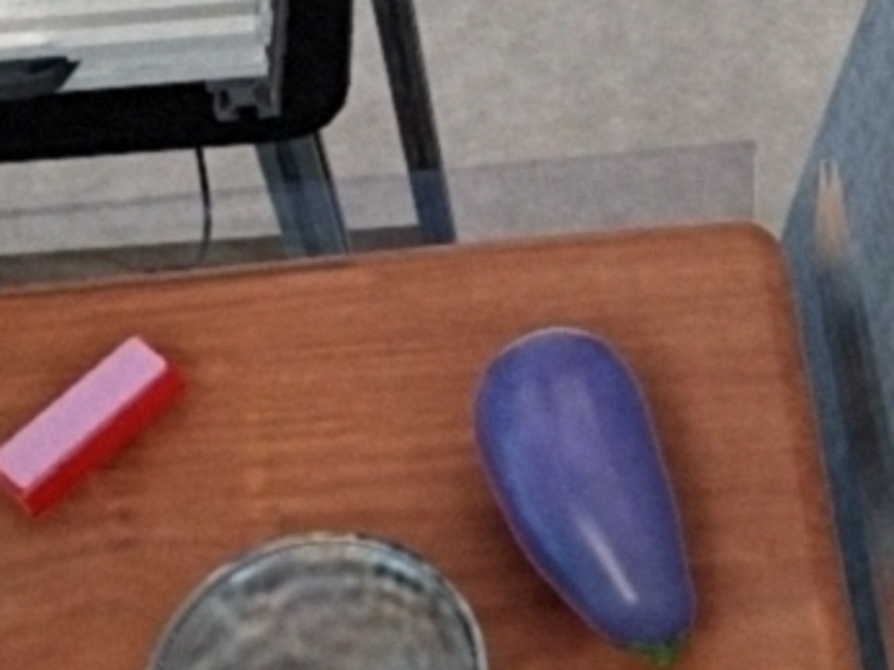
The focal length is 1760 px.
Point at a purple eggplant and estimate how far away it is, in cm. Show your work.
Pixel: (591, 429)
Edges: (530, 334), (637, 654)
Apparent size = sqrt((637 - 530)^2 + (654 - 334)^2) = 337 px
Physical size ≈ 7.2 cm
Depth = focal length * physical size / apparent size = 1760 * 7.2 / 337 = 37.6 cm
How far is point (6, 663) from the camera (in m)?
0.396
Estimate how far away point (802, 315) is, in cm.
52.7
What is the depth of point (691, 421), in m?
0.415
